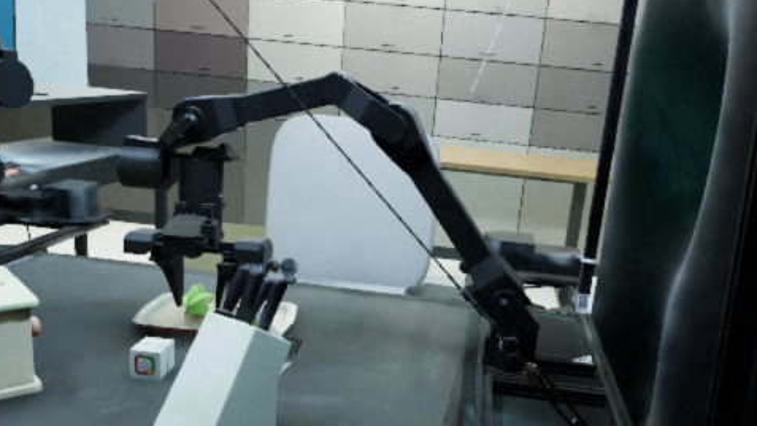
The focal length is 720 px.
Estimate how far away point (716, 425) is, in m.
0.513
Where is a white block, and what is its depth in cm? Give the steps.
Location: (227, 352)
Opposite edges: (179, 372), (277, 419)
Apparent size = sqrt((277 - 179)^2 + (419 - 372)^2) = 109 px
True size ≈ 11.5 cm
Depth = focal length * true size / apparent size = 720 * 11.5 / 109 = 76.0 cm
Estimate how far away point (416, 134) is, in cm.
87.9
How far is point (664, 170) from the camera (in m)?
0.995
